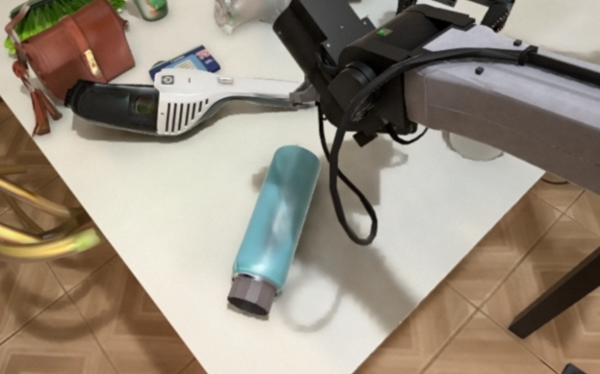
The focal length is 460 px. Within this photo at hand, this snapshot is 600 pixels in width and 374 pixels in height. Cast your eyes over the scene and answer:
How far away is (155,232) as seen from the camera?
69.4 cm

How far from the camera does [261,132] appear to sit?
791 mm

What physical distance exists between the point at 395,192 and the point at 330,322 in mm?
221

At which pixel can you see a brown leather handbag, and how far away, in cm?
[94,43], 81.3 cm

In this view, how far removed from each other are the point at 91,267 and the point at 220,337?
3.344 feet

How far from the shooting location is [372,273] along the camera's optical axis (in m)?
0.66

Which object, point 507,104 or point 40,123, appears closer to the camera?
point 507,104

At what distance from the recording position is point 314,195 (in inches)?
28.51

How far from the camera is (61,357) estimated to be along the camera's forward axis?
130.9 cm

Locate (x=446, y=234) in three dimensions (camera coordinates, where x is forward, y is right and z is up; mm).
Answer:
(689, 201, -65)

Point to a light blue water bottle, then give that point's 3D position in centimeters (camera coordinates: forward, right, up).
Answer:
(285, 171), at (66.0, -2.3, 2.2)

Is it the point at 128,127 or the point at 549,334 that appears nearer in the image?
the point at 128,127

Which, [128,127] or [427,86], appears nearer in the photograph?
[427,86]

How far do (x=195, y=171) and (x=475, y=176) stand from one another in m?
0.43

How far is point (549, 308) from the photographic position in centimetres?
116.1

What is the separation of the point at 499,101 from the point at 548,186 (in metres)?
1.48

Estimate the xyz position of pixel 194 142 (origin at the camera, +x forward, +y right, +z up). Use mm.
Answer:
(782, -184, 76)

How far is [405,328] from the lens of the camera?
1360mm

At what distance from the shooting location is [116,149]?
0.78 m
